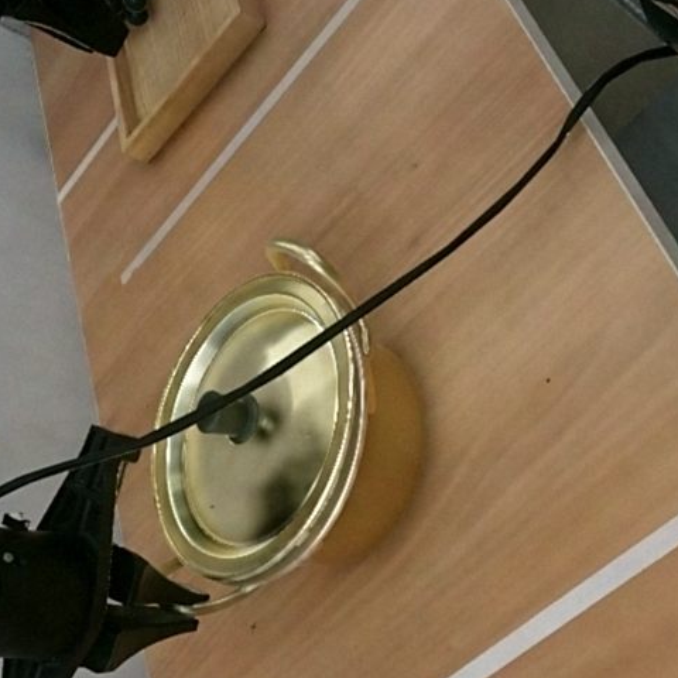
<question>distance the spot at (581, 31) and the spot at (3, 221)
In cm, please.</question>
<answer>76.8 cm.</answer>
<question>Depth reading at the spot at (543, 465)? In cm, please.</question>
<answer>50.8 cm.</answer>
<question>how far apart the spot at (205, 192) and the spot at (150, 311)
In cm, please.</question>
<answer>10.1 cm.</answer>
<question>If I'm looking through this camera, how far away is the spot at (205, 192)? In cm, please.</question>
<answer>80.8 cm.</answer>
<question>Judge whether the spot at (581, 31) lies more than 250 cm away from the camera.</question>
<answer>No.</answer>
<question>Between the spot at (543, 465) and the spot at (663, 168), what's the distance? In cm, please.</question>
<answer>100.4 cm.</answer>
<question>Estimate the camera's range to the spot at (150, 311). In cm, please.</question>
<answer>82.3 cm.</answer>
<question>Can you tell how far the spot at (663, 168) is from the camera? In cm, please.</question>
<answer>140.9 cm.</answer>
